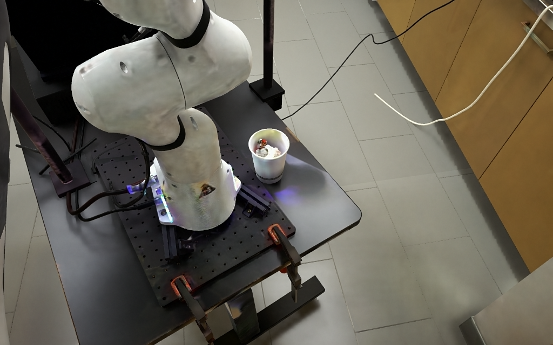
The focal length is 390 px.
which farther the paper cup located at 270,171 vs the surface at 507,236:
surface at 507,236
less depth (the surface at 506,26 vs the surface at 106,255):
surface at 106,255
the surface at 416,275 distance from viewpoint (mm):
1522
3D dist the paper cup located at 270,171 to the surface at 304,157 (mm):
131
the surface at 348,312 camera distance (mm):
1426
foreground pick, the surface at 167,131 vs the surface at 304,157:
surface at 167,131
